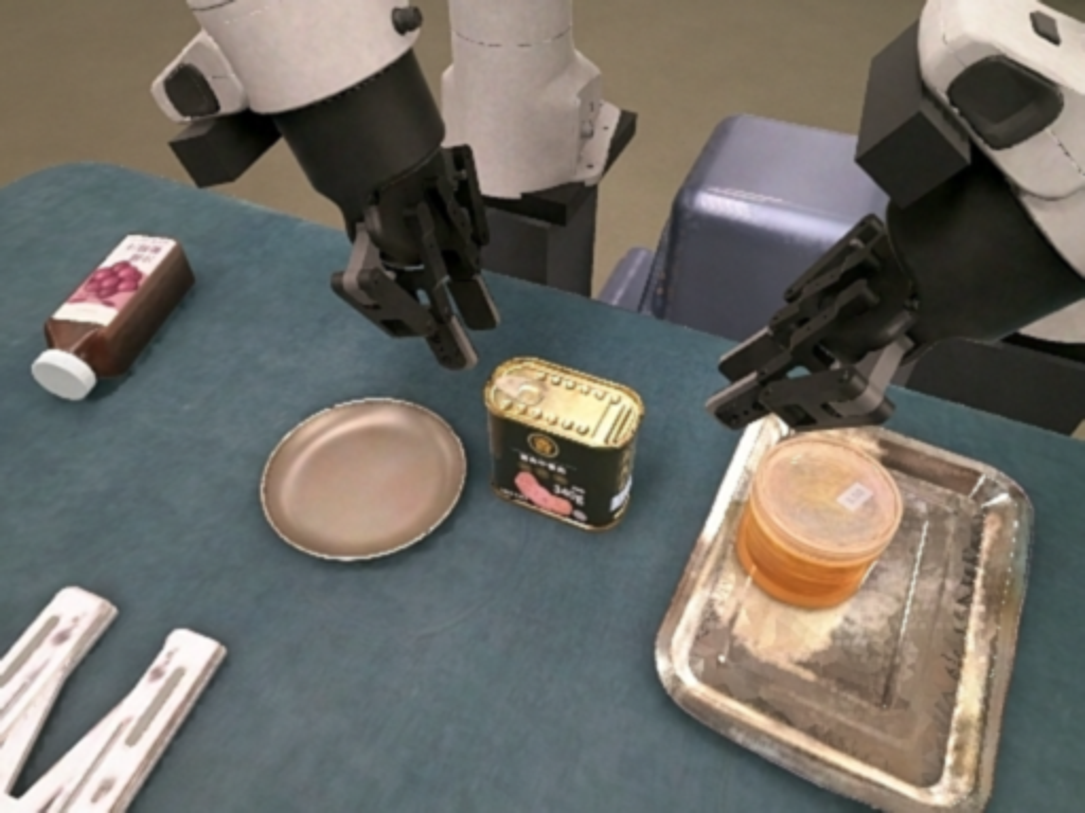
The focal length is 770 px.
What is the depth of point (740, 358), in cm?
41.4
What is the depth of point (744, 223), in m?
0.734
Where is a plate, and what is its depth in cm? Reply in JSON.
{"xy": [371, 464], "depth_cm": 55.0}
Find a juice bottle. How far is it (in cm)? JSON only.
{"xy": [132, 299], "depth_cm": 60.4}
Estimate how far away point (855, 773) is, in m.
0.396
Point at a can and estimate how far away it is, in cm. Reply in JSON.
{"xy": [564, 462], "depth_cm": 47.3}
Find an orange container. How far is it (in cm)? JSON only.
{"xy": [816, 581], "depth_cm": 44.8}
